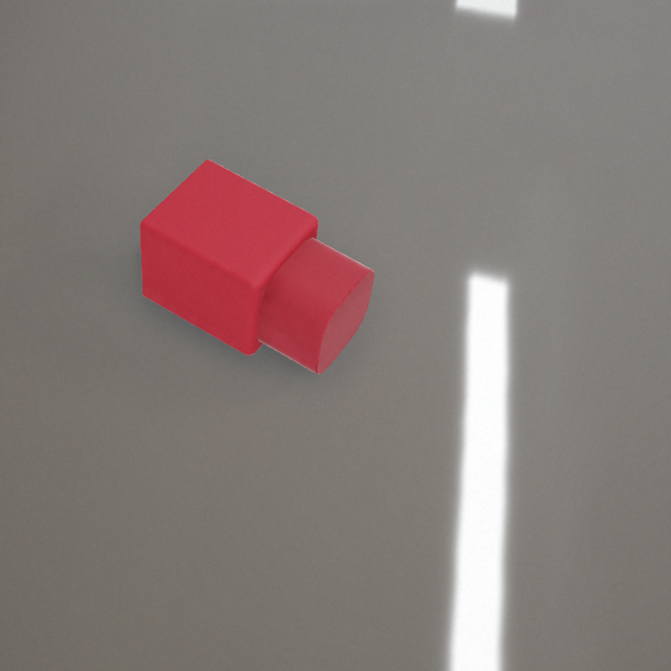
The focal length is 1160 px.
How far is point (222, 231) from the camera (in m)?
0.310
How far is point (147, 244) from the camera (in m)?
0.314
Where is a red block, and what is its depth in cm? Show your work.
Location: (233, 232)
Endpoints: (152, 211), (357, 330)
Span in the image = √((357 − 152)² + (330 − 211)²) = 237 px
True span ≈ 6.5 cm
Distance from the camera = focal length × true span ÷ span in the image = 1160 × 6.5 ÷ 237 = 31.8 cm
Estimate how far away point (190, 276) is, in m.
0.313
